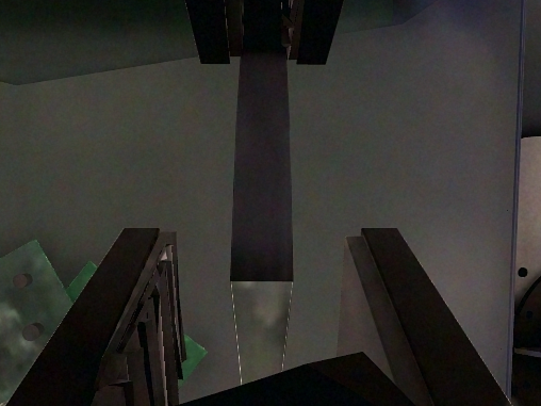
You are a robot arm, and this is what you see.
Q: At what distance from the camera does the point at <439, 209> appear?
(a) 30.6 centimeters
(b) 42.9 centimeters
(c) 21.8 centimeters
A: (c) 21.8 centimeters
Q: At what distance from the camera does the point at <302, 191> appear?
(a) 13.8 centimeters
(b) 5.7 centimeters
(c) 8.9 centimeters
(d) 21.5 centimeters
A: (d) 21.5 centimeters
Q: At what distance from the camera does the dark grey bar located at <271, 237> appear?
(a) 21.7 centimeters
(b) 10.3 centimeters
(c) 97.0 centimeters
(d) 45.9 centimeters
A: (b) 10.3 centimeters
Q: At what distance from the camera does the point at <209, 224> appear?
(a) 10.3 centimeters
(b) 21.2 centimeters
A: (b) 21.2 centimeters
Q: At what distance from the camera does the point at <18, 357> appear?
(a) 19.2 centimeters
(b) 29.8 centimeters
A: (a) 19.2 centimeters
